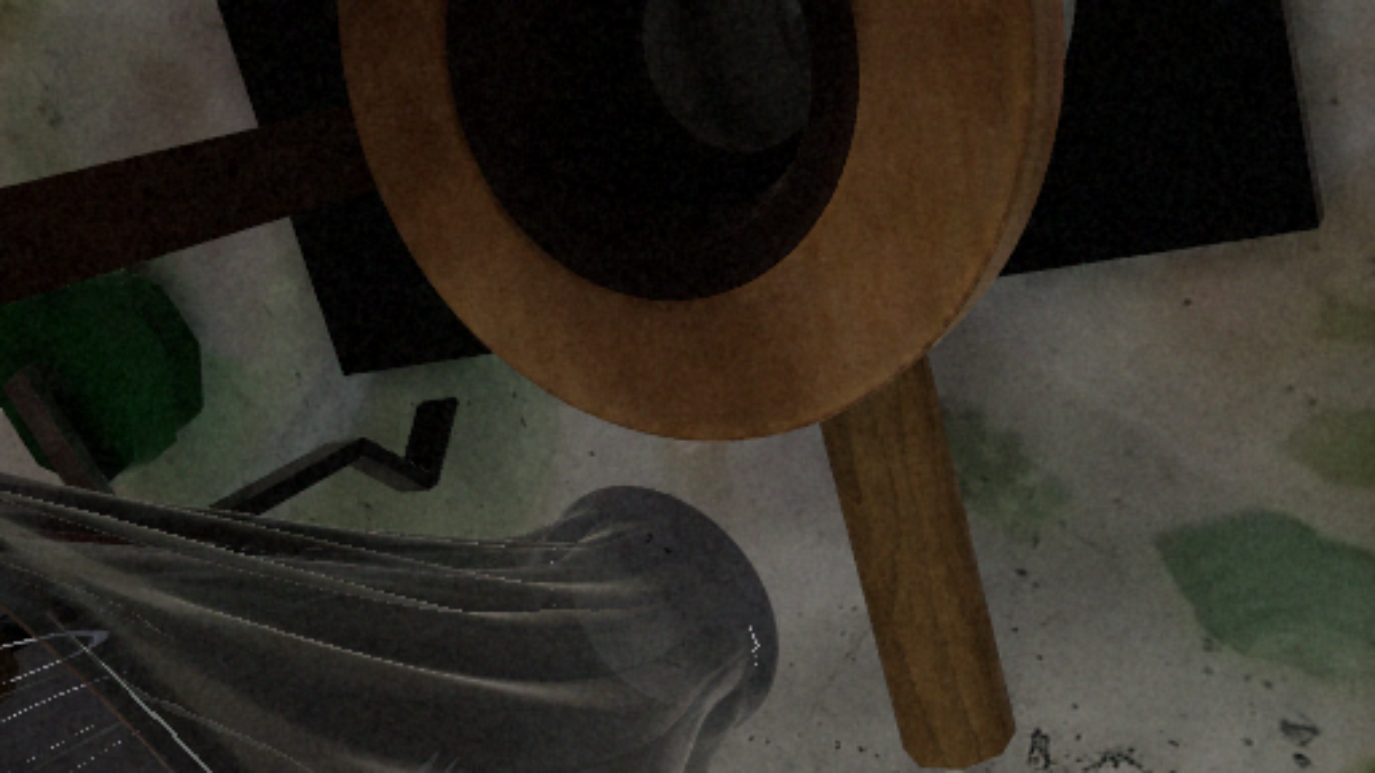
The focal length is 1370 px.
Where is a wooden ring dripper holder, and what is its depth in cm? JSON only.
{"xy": [527, 191], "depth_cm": 18.7}
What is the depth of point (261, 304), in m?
0.36
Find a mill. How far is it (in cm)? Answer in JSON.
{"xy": [965, 709], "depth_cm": 22.3}
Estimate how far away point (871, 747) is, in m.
0.31
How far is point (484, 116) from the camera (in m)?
0.19
